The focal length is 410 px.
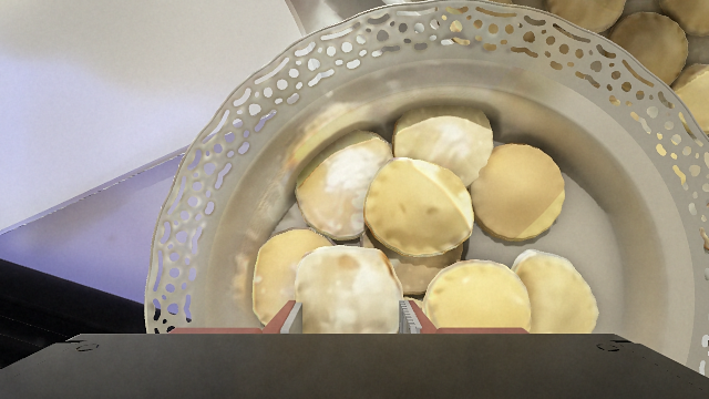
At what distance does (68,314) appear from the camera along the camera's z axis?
0.876ft

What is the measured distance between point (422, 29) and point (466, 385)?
24.2 cm

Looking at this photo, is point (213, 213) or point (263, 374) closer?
point (263, 374)

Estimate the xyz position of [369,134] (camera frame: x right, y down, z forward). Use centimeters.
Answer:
(0.8, -3.3, 21.1)

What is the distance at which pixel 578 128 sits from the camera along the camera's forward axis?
19.9 cm

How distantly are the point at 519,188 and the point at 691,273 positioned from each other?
0.302ft

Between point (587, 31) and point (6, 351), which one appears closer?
point (587, 31)

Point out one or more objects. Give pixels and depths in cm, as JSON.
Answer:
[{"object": "silver serving dish", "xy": [634, 256], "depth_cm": 21.3}, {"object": "floury yellow pastry", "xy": [327, 210], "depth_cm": 20.9}, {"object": "large silver baking tray", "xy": [701, 50], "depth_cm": 29.3}]

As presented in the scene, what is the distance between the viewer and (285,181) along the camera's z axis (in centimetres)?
20.5

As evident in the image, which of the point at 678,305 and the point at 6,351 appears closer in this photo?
the point at 678,305

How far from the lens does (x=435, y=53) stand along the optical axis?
0.195 metres

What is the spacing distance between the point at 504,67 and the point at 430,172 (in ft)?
0.199

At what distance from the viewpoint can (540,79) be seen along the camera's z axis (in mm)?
196

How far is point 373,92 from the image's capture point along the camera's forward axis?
0.640 ft

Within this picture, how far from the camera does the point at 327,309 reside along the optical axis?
0.181 meters

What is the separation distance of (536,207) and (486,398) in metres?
0.158

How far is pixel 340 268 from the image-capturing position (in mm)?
185

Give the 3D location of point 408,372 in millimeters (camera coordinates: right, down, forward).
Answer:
(11, 34, 81)
